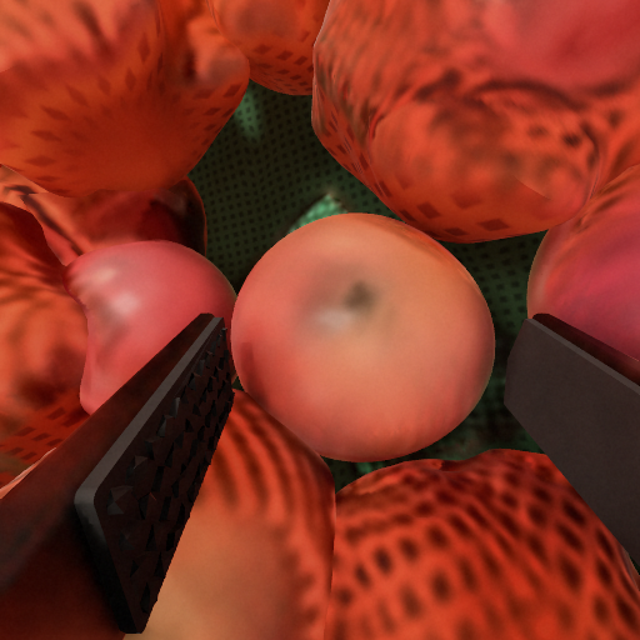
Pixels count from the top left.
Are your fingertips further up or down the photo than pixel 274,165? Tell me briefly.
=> In the photo, the fingertips appear further down.
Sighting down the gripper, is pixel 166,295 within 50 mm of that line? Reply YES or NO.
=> NO
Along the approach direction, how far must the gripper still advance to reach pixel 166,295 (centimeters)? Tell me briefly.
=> For the fingertips to be even with pixel 166,295, the arm must advance 2.9 cm.
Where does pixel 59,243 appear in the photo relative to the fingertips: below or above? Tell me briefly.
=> In the photo, pixel 59,243 is above the fingertips.
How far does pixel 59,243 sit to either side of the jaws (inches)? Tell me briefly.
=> The lateral shift required before the jaws line up with pixel 59,243 is 4.1 in left.
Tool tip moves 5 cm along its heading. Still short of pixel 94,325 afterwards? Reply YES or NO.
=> NO
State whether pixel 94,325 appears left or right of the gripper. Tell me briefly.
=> Measured against the claw, pixel 94,325 lies left.
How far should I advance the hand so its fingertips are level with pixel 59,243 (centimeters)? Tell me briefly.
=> For the fingertips to be even with pixel 59,243, the arm must advance 4.5 cm.
